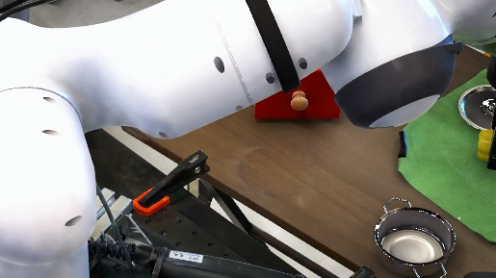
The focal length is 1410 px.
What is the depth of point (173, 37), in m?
1.140
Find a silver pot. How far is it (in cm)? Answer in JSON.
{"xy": [425, 249], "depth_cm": 174.8}
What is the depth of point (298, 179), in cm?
183.6
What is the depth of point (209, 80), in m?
1.143
